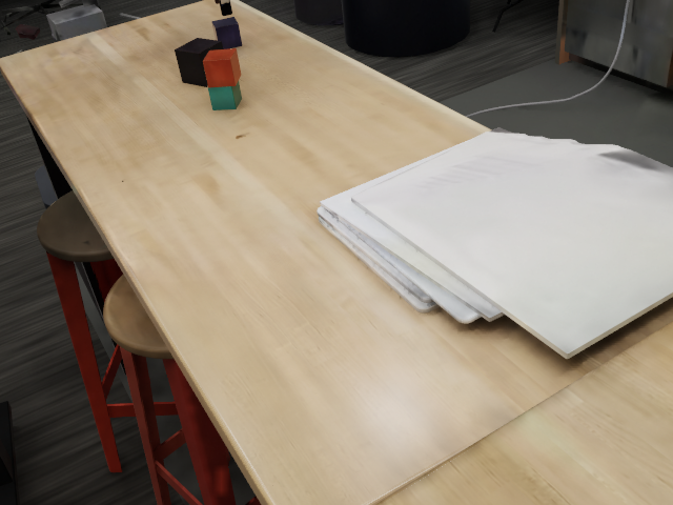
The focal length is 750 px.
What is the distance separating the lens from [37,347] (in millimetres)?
2411

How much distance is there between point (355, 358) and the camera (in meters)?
0.789

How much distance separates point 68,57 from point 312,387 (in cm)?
122.5

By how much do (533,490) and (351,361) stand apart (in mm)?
231

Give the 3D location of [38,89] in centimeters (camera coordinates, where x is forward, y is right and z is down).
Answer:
(152.9, -61.7, -33.6)

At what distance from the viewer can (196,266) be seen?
0.956m

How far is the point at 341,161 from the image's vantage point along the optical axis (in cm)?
113.8

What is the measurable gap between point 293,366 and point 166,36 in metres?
1.163

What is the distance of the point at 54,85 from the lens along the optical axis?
1538mm

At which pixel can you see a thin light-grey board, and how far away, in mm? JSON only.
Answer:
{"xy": [425, 308], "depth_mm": 830}

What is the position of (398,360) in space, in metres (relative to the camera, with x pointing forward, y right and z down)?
(0.780, 0.064, 0.112)

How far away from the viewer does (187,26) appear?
1749mm

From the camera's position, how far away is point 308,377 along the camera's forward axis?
774 millimetres

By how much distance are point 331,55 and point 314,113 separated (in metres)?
0.262

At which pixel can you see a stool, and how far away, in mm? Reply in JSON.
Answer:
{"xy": [66, 226], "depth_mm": 1629}

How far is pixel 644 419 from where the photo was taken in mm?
681

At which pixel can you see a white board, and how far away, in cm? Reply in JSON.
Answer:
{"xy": [455, 310], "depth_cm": 79.7}

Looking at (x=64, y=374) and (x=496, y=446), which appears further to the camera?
(x=64, y=374)

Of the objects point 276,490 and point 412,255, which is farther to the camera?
point 412,255

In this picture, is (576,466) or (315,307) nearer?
(576,466)

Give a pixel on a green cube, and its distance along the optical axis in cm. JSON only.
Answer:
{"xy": [229, 98], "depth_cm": 132.5}
